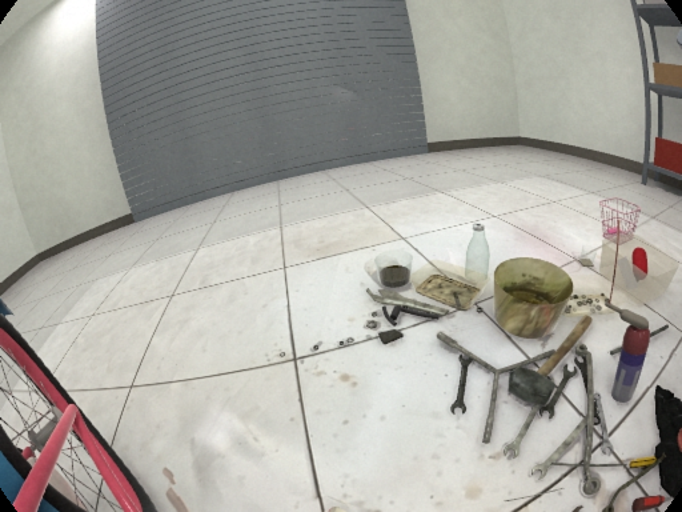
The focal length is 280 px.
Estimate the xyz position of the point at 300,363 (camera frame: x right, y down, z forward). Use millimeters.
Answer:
(-75, 197, 493)

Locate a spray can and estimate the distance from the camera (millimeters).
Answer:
(633, 339), 234 millimeters

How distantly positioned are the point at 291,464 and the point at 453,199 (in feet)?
3.816

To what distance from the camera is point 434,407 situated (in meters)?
0.365

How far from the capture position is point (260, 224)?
4.175 feet

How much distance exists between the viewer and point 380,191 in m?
1.450

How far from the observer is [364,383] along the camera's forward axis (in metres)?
0.432

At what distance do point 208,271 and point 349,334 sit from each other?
610mm

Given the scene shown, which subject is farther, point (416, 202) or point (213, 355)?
point (416, 202)

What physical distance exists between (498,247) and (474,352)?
426 mm

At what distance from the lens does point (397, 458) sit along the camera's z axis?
0.304 m

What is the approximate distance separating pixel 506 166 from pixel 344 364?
186.8 centimetres

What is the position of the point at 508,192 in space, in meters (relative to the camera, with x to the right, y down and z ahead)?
(0.796, -0.301, 1.170)

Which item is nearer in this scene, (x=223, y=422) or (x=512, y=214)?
(x=223, y=422)

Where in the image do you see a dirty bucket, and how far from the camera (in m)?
(544, 284), 0.497 m

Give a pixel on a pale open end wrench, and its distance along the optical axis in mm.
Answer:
(560, 451), 232 mm

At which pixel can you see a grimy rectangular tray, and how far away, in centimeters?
[436, 282], 64.9 centimeters

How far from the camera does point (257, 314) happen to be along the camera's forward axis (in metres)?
0.652

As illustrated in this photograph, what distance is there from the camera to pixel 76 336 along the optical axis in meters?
0.634

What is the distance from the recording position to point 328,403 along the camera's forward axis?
15.98 inches

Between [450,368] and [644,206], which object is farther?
[644,206]
